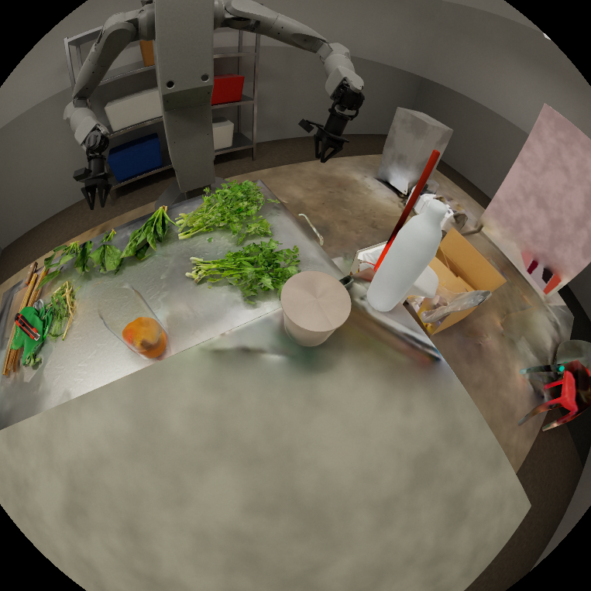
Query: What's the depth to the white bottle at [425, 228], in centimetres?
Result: 31.8 cm
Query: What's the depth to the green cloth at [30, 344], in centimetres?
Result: 41.3 cm
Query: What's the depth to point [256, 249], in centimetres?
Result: 60.6 cm
